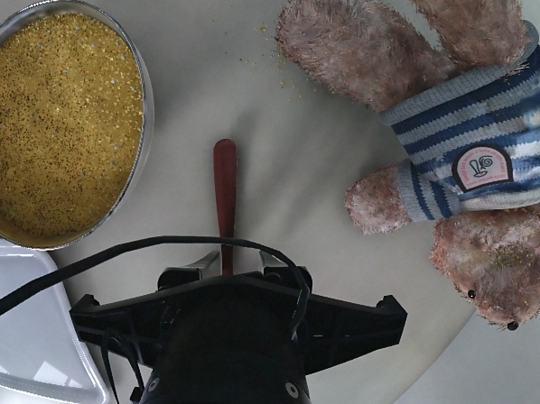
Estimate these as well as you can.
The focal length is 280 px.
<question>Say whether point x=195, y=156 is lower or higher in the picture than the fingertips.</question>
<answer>Higher.</answer>
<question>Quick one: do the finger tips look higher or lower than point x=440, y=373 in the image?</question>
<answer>Higher.</answer>
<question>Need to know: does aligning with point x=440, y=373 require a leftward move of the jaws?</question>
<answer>No.</answer>
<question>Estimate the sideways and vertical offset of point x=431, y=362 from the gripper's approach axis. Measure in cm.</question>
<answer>25.1 centimetres to the right, 19.0 centimetres down.</answer>
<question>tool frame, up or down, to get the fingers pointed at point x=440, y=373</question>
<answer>Down.</answer>
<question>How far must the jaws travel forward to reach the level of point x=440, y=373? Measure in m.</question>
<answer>0.024 metres.</answer>
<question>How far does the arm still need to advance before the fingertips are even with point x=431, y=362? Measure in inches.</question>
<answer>1.7 inches.</answer>
